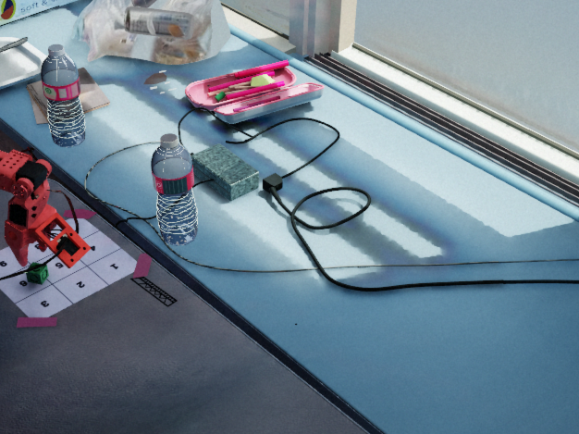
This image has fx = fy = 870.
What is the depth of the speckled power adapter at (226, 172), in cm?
168.6
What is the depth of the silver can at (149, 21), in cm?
182.5
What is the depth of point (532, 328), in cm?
136.4
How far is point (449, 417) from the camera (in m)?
1.210
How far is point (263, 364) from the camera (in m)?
1.210
